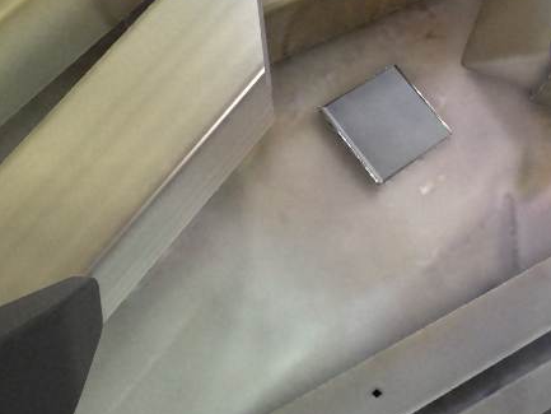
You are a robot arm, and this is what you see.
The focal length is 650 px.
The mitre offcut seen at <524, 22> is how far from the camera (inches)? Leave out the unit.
11.4

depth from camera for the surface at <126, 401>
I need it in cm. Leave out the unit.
28.1

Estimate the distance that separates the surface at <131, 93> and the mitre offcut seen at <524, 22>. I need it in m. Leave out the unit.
0.185

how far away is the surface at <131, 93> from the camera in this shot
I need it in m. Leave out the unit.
0.214

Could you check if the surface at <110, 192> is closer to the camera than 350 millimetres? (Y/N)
Y

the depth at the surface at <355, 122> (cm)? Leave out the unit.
30.4

